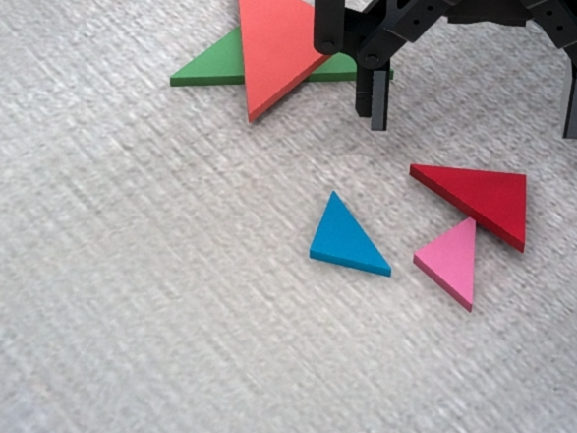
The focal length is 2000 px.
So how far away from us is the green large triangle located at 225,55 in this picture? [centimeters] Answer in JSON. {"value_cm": 91.2}
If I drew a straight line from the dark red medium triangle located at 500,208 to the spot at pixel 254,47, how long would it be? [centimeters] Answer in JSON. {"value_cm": 14.3}
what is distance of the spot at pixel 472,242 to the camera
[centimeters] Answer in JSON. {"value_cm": 83.9}
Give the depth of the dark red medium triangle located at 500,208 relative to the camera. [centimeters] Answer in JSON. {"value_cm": 84.4}
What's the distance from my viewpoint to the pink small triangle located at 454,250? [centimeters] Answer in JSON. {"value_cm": 83.6}
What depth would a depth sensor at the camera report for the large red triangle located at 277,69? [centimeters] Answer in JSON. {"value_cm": 89.9}
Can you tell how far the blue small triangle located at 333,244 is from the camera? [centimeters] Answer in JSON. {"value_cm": 83.7}
